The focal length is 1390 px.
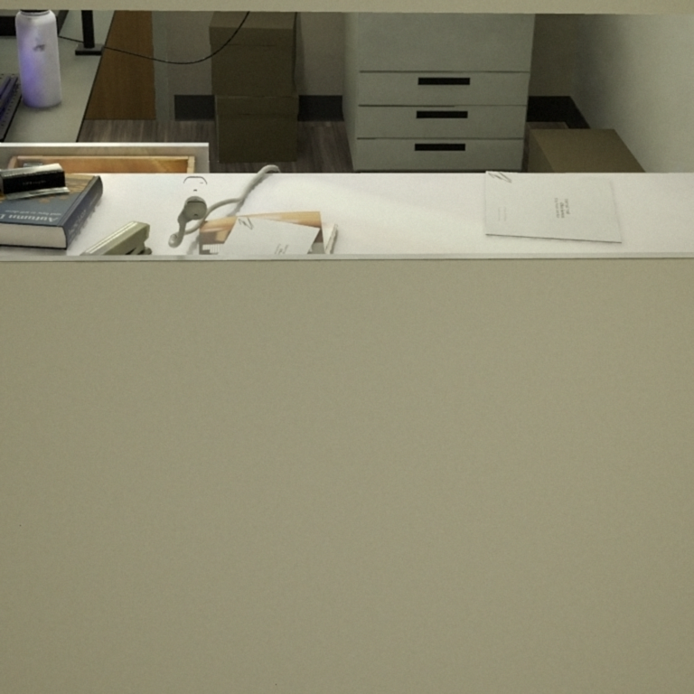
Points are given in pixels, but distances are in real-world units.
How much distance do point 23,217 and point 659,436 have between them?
1.11m

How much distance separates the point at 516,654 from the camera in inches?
97.35

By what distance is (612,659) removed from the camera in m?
2.49

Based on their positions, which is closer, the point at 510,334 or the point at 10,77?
the point at 510,334

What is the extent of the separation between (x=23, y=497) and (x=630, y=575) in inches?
40.87

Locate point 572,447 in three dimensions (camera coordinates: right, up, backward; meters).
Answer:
(0.368, -0.165, -2.266)

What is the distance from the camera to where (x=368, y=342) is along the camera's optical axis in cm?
214.6

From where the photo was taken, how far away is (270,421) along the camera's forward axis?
220.4 centimetres

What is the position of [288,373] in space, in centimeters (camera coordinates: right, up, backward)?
(-9.1, -4.2, -216.4)

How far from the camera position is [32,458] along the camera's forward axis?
220.7cm

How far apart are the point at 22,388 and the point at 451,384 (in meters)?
0.67

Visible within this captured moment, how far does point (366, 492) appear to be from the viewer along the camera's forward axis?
2.28 metres

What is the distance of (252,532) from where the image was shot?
7.564 ft

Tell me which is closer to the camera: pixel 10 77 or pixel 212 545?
pixel 212 545

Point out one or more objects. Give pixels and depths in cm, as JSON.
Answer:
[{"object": "power cord", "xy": [191, 208], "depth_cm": 203.0}, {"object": "magazine", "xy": [210, 240], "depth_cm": 231.8}, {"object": "white bottle", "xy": [42, 34], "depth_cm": 308.4}, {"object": "hardcover book", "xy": [27, 222], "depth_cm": 231.0}, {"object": "large envelope", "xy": [560, 200], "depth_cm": 256.5}]

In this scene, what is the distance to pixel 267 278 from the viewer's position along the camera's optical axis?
6.831 ft

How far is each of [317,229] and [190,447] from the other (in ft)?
1.43

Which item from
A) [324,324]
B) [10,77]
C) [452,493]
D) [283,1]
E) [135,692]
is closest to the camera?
[283,1]
